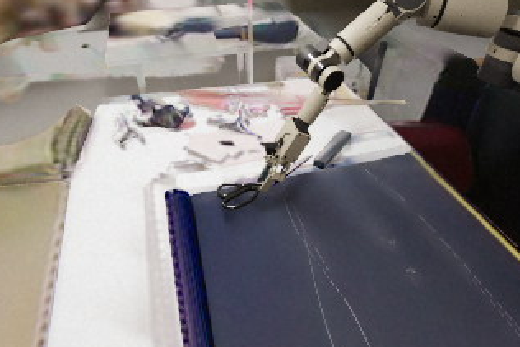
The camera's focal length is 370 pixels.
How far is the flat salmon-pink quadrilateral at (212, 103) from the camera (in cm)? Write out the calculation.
Actual size ≈ 20.6 cm
Edges: (186, 102), (238, 105)
Apparent size = √((238 − 186)² + (105 − 102)²) = 52 px
Distance from the camera = focal length × actual size ÷ apparent size = 370 × 20.6 ÷ 52 = 146.6 cm
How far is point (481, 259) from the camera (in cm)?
85.2
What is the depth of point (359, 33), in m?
0.808
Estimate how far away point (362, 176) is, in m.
1.081
